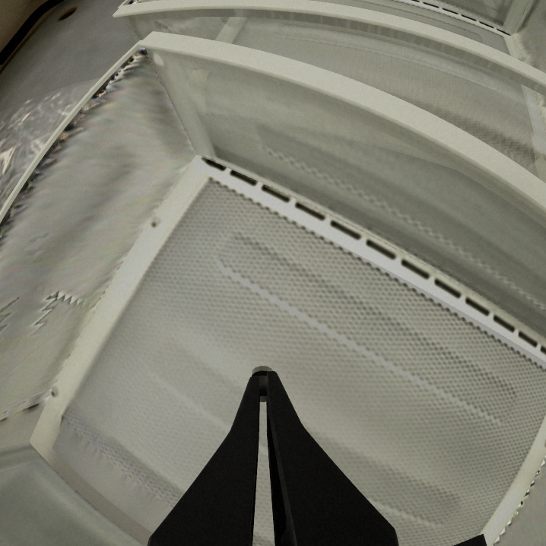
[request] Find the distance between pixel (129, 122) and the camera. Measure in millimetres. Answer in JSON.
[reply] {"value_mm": 134}
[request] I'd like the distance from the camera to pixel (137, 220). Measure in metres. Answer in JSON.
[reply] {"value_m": 0.182}
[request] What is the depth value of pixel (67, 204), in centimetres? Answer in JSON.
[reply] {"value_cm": 12.4}
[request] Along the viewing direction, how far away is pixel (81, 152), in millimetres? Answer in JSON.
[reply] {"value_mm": 117}
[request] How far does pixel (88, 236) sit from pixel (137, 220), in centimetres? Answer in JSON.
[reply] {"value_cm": 3.9}
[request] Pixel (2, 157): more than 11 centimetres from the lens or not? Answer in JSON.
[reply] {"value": true}
